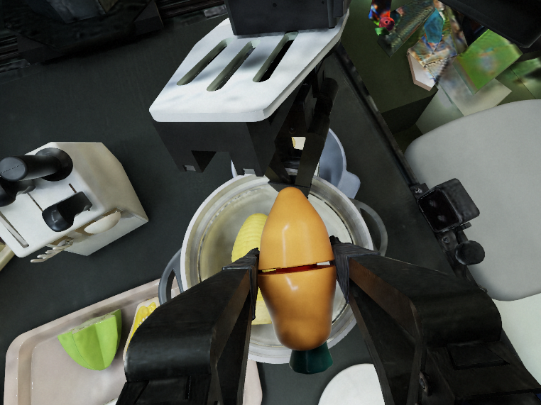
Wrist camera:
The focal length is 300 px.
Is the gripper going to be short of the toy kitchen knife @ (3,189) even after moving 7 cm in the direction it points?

No

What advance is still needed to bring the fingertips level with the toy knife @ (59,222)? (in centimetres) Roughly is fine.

Something like 5 cm.

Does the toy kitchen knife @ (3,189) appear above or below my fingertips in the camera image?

In the camera image, the toy kitchen knife @ (3,189) is above the fingertips.

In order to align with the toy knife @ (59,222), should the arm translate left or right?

Left, as far as I can tell.

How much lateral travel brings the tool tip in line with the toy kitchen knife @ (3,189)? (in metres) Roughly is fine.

Should be 0.17 m to the left.

